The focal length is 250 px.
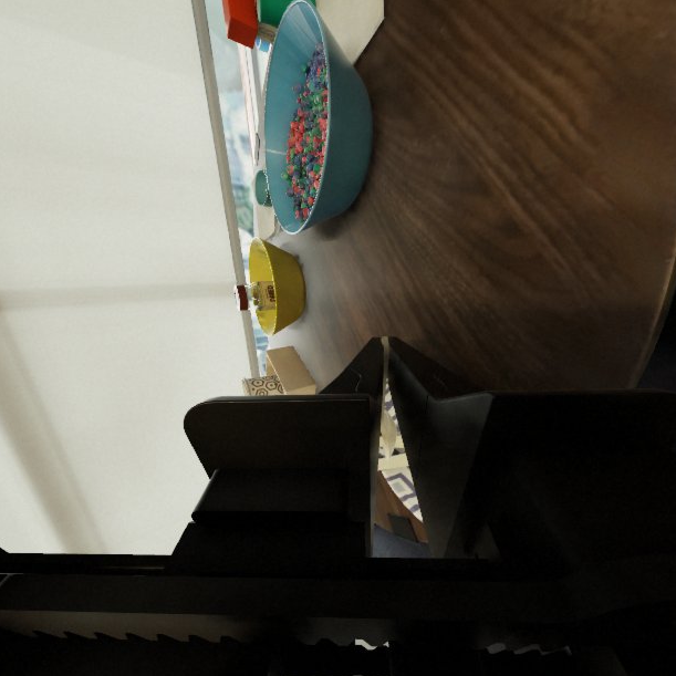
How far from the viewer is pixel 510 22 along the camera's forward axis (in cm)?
14.7

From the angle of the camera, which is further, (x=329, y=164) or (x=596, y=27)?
(x=329, y=164)

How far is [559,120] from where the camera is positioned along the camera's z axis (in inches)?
5.21

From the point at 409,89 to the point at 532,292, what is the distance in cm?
19.4

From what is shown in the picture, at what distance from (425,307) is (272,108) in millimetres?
296

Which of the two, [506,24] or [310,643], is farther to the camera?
[506,24]

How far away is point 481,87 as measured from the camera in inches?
6.47

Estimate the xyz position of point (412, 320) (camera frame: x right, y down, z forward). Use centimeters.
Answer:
(7.5, -1.5, 24.2)

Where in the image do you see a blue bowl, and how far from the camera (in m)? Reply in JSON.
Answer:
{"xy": [288, 66], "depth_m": 0.281}

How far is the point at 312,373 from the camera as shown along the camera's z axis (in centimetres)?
49.6

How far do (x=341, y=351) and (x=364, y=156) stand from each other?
0.769 feet

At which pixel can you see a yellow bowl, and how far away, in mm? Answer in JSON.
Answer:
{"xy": [287, 301], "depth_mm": 419}

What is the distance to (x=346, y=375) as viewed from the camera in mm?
69

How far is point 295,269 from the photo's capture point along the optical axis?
0.436 meters

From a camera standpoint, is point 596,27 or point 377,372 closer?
point 377,372

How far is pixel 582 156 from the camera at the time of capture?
0.411 ft

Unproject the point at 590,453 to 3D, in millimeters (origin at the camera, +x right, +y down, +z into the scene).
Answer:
(36, 17, 33)

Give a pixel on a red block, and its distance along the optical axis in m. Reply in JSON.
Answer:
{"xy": [245, 13], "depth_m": 0.308}

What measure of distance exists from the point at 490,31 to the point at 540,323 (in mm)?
178

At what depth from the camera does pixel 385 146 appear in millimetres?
244
